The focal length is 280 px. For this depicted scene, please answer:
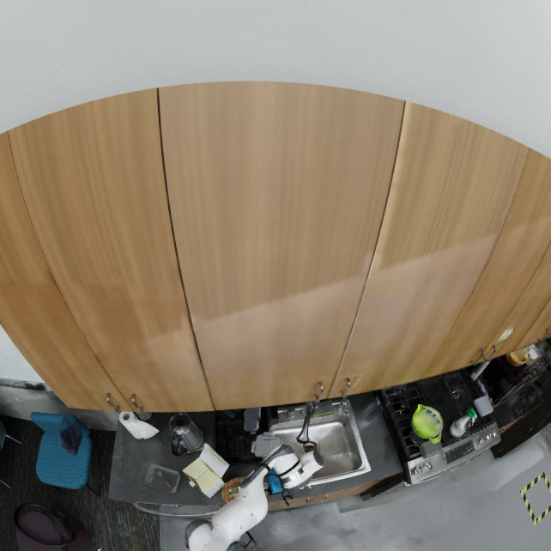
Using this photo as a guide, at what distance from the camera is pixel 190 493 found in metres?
1.08

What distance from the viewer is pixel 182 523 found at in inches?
57.56

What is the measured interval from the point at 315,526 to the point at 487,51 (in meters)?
2.89

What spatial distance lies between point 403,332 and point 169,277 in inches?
29.39

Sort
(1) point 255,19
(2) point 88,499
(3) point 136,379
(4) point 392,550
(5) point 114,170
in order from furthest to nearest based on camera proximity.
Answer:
(2) point 88,499, (4) point 392,550, (3) point 136,379, (1) point 255,19, (5) point 114,170

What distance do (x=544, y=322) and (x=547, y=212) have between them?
0.96m

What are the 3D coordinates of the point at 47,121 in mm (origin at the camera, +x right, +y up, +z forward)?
(-427, 298, 353)

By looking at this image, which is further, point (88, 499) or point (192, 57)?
point (88, 499)

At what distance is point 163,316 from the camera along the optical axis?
67.6 cm

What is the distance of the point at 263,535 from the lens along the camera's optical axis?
1445 mm

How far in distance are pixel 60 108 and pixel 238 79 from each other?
20.93 inches

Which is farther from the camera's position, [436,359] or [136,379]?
[436,359]

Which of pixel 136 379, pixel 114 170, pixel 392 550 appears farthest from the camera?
pixel 392 550

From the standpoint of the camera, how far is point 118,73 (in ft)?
1.80

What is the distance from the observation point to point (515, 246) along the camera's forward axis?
0.72m

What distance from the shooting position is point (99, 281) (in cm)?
58.3

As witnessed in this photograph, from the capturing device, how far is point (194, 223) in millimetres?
547

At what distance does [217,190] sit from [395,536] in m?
2.57

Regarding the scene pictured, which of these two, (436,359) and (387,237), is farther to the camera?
(436,359)

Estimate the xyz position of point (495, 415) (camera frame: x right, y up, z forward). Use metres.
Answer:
(1.562, -0.964, 1.382)

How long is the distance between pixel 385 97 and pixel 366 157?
0.431ft

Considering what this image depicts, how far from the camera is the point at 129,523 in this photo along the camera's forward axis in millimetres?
1376

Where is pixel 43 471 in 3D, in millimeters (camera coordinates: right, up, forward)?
(-1759, -1436, 1222)
